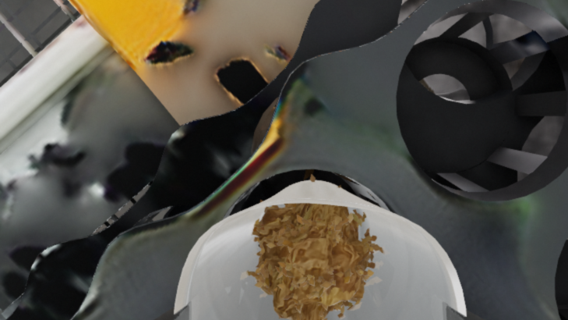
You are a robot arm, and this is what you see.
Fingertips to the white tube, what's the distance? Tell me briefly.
Around 0.189 m to the white tube.
